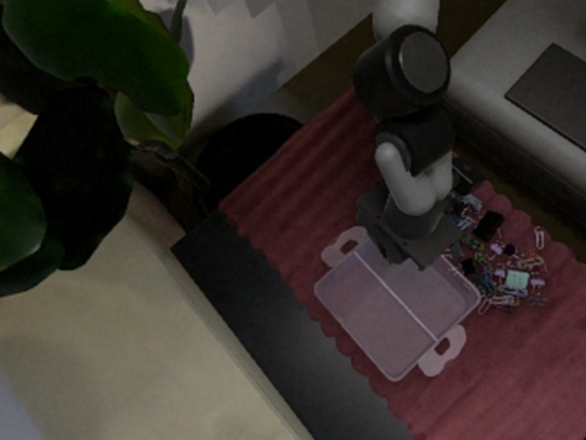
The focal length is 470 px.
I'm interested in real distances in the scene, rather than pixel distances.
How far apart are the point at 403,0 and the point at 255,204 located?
1.208 feet

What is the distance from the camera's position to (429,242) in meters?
0.471

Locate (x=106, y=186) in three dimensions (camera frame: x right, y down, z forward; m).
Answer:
(-0.154, -0.029, 0.421)

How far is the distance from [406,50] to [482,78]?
576 millimetres

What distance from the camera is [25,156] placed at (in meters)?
0.377

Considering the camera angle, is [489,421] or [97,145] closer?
[97,145]

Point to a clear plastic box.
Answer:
[426,311]

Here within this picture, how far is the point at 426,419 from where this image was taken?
0.537m

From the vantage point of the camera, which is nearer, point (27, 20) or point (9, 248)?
point (9, 248)

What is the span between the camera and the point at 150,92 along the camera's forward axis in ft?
0.968

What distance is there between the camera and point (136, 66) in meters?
0.290

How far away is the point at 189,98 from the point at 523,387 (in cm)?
47.5

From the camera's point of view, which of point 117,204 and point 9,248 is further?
point 117,204

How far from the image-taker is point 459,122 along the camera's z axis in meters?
0.923

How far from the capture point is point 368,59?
37.2 centimetres

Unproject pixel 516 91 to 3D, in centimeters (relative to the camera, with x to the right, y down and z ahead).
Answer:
(40.6, -23.4, 80.9)

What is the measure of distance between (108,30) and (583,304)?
0.564 metres

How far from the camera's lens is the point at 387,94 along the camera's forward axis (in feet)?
1.186
